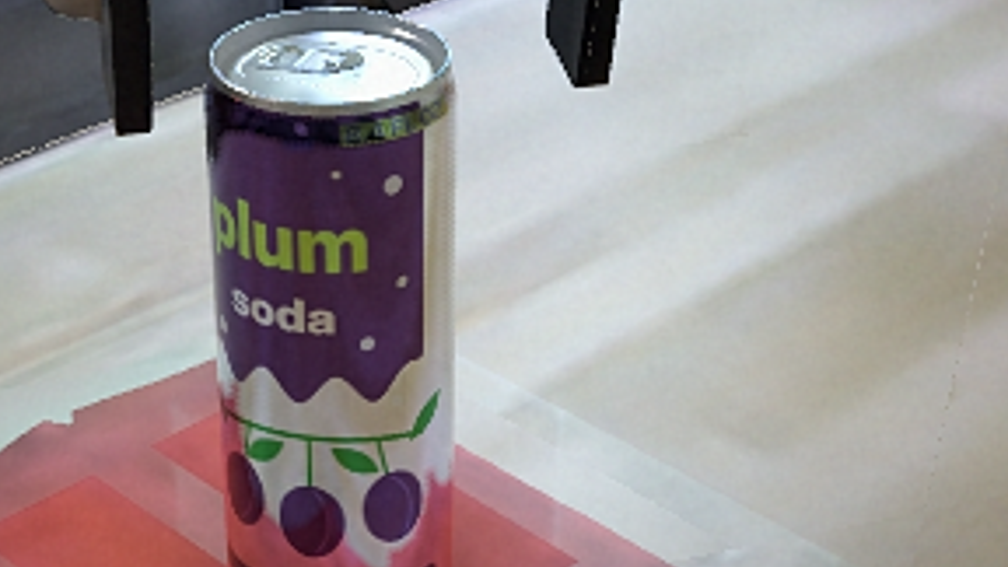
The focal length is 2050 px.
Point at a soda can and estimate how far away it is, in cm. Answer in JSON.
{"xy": [292, 89], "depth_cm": 41.7}
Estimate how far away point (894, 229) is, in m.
0.647
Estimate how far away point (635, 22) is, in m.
0.800
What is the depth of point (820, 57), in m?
0.768
